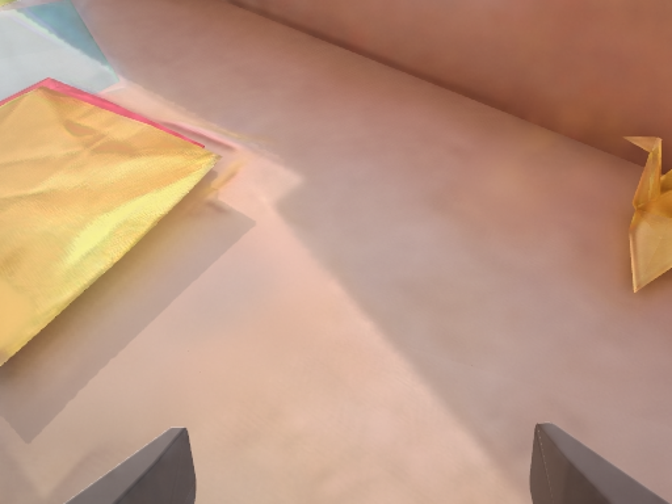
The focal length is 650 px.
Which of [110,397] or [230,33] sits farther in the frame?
[230,33]

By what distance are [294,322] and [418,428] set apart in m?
0.073

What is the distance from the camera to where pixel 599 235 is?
34.1 cm

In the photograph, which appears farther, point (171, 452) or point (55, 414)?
point (55, 414)

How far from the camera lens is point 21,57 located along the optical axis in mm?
462

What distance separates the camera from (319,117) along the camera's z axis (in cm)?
42.0

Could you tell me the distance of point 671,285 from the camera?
315 millimetres

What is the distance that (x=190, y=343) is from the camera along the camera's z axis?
28.0 centimetres

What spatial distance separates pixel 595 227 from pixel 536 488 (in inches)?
10.39

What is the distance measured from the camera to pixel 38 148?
359mm

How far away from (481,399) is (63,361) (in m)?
0.173

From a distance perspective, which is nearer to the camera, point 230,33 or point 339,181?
point 339,181

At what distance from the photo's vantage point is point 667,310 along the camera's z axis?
30.3 centimetres

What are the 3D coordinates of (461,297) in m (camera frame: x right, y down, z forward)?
(0.059, 0.021, 0.305)

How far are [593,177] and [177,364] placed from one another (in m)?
0.259

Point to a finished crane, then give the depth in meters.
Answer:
(643, 238), 0.327 meters

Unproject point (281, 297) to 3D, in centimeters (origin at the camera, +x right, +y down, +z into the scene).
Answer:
(-2.5, 2.1, 30.1)

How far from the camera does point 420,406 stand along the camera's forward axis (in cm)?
26.0
